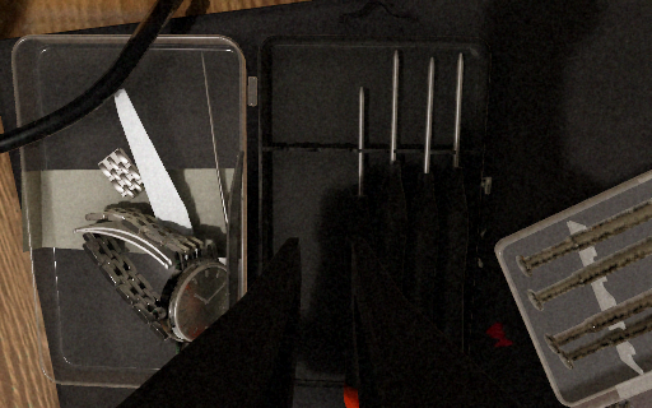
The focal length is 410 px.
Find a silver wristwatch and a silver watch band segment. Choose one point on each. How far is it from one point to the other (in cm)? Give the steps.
Silver wristwatch: at (187, 286), depth ≈ 12.7 cm
Silver watch band segment: at (124, 180), depth ≈ 14.2 cm
Offset across the image ≈ 4.4 cm
Depth offset = 14.2 - 12.7 = 1.5 cm
Distance = √(offset across the image² + depth offset²) = √(4.4² + 1.5²) = 4.6 cm
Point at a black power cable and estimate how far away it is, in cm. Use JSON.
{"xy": [115, 72], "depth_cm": 12.4}
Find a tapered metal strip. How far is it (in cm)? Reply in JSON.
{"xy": [148, 160], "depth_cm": 13.6}
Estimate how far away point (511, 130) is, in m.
0.140
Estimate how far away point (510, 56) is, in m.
0.136
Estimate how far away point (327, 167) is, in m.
0.142
